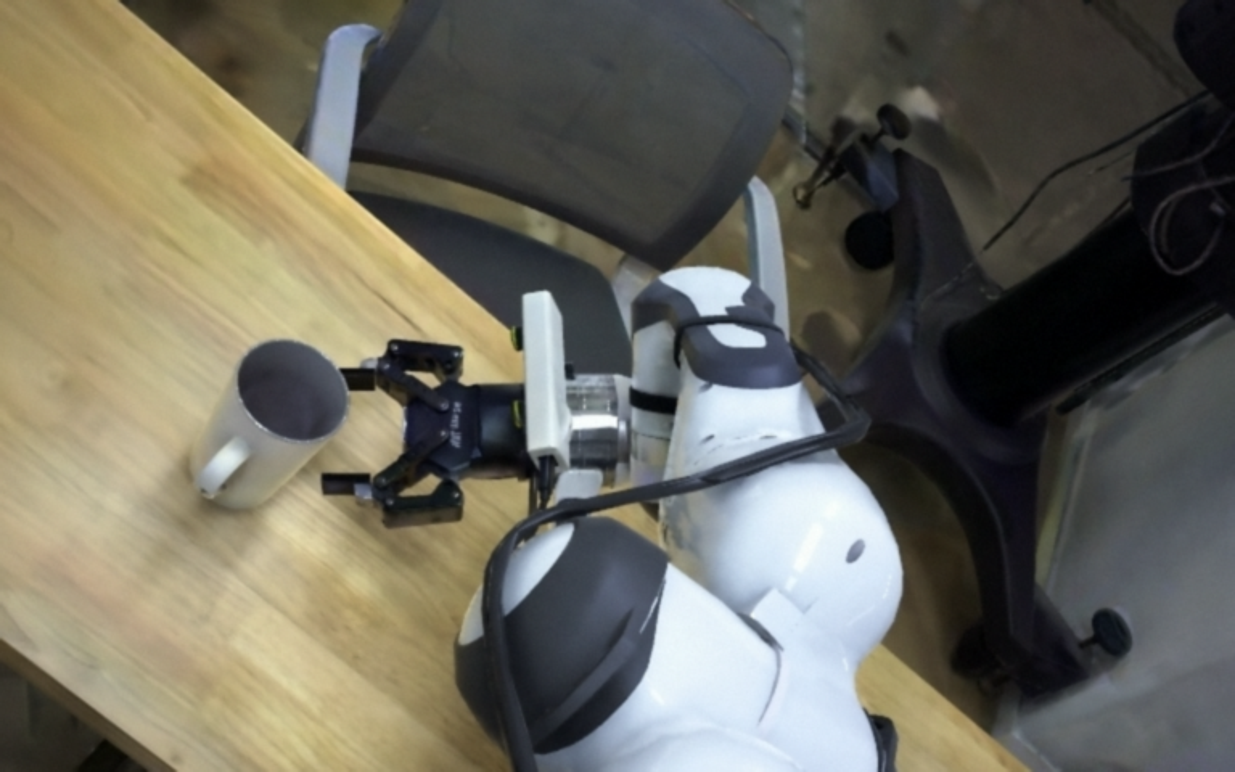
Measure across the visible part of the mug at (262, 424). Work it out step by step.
True size ≈ 8.0 cm
Edge pixels: (217, 399), (316, 453)
Size in the image = √((316 − 217)² + (453 − 399)²) = 113 px
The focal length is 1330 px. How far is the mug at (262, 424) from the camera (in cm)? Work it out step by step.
Depth = focal length × true size / size in the image = 1330 × 8.0 / 113 = 94.2 cm
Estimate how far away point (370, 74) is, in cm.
137.2
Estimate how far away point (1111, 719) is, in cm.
221.8
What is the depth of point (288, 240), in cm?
116.1
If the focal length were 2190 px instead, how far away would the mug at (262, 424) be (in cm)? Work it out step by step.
Depth = focal length × true size / size in the image = 2190 × 8.0 / 113 = 155.0 cm
